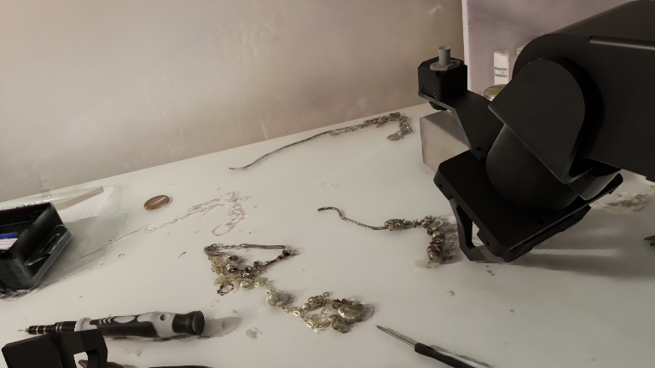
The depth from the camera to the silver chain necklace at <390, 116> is 64 cm.
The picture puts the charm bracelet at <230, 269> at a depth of 41 cm.
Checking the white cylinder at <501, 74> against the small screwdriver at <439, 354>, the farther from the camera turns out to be the white cylinder.
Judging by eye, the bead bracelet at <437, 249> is 38 cm from the camera.
